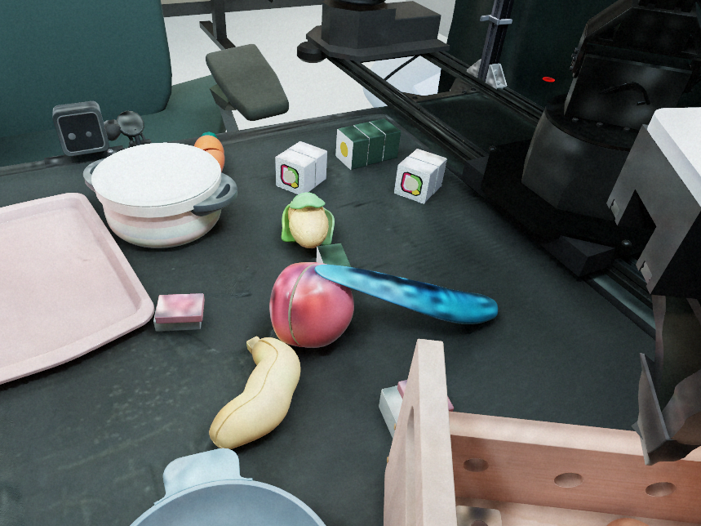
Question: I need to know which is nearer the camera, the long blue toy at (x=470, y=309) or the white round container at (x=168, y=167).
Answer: the long blue toy

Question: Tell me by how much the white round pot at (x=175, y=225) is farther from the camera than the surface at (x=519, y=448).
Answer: 19.6 cm

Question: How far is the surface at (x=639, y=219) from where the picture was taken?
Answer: 13.3 cm

